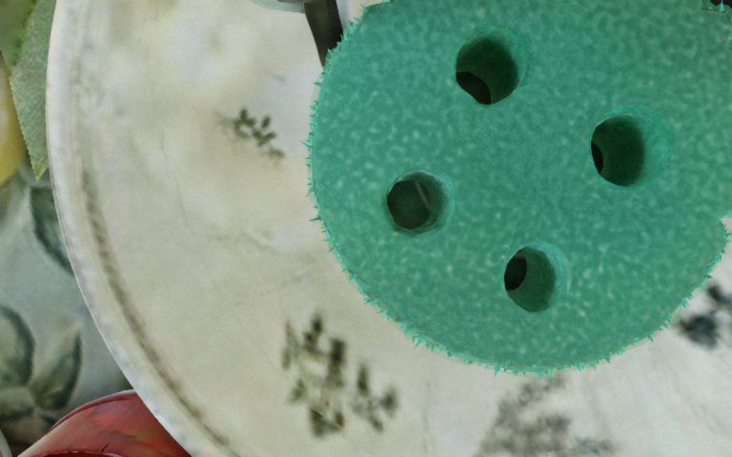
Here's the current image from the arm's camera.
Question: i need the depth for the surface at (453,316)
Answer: 12.8 centimetres.

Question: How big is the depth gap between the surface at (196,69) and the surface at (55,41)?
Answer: 4.0 centimetres.

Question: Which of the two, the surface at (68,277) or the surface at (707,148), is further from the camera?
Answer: The surface at (68,277).

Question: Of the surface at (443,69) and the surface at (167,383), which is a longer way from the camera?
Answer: The surface at (167,383).

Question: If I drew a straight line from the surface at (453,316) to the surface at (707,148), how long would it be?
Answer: 6.5 centimetres.

